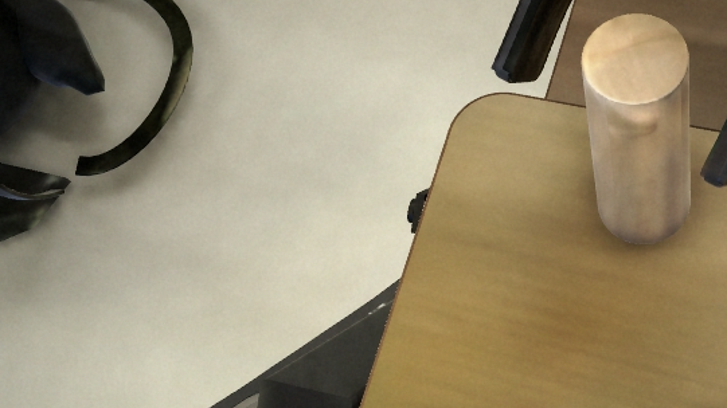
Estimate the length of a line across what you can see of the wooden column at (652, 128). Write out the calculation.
True size ≈ 2.9 cm
Edge pixels: (588, 129), (689, 128)
Apparent size = sqrt((689 - 588)^2 + (129 - 128)^2) = 101 px
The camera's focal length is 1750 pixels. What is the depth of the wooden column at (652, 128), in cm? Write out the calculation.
Distance = focal length * true size / apparent size = 1750 * 2.9 / 101 = 50.2 cm
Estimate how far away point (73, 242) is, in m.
1.55
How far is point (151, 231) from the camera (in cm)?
154.3
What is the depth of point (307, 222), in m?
1.52
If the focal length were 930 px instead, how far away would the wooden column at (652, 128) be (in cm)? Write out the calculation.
Distance = focal length * true size / apparent size = 930 * 2.9 / 101 = 26.7 cm
